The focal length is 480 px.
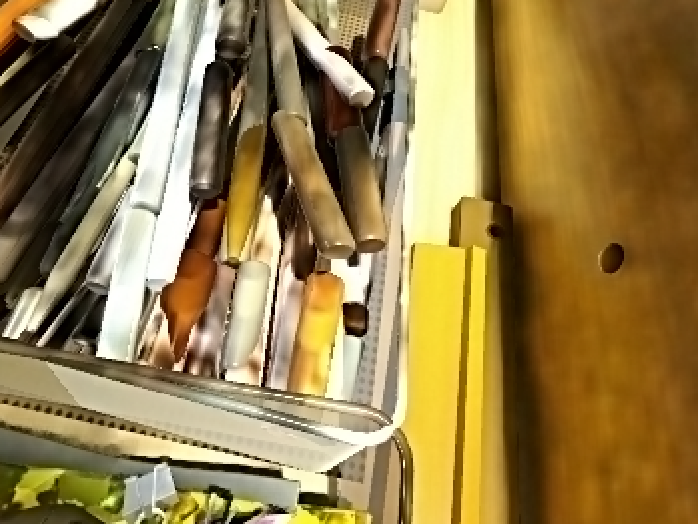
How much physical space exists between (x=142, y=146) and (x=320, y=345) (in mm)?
77

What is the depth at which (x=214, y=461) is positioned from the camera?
0.135m

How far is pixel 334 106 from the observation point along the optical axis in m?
0.145

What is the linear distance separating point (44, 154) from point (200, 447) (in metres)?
0.098

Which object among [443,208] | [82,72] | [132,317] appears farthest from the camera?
[443,208]

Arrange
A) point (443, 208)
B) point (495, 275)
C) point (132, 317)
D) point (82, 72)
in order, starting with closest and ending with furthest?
point (132, 317) < point (82, 72) < point (495, 275) < point (443, 208)

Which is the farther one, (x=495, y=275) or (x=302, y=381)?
(x=495, y=275)

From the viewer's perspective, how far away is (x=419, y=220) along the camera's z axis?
0.633 feet

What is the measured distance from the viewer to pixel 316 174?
0.122 metres

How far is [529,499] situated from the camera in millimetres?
145

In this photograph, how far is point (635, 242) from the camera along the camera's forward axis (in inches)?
4.95

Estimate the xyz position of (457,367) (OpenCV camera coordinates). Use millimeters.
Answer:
(31, 32, 151)

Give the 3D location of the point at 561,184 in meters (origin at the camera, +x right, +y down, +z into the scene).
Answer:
(0.068, -0.026, 0.165)

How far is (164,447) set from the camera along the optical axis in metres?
0.133

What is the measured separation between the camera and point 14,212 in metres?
0.129

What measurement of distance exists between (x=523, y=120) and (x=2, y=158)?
0.202 meters

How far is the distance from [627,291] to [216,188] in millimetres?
107

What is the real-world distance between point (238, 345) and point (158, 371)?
2.7 centimetres

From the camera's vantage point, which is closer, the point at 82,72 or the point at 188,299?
the point at 188,299

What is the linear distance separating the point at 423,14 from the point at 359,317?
198 mm

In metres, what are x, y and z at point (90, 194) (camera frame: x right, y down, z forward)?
(-0.075, -0.020, 0.131)

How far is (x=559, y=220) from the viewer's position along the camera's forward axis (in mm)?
161

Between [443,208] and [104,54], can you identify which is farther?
[443,208]
